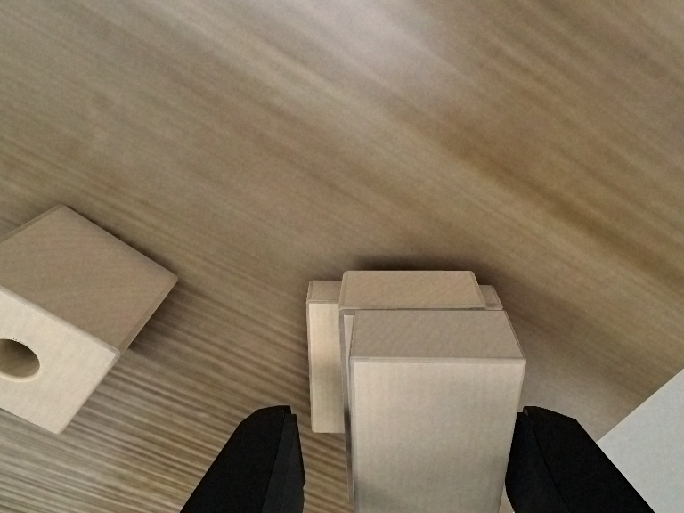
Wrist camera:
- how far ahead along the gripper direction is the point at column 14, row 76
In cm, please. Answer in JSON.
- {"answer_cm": 2.8}
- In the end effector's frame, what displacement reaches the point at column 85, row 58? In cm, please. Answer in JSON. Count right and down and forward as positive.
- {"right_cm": -6.4, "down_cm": -7.4, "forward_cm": 2.8}
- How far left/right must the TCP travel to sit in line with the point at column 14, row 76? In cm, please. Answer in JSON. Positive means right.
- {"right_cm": -7.9}
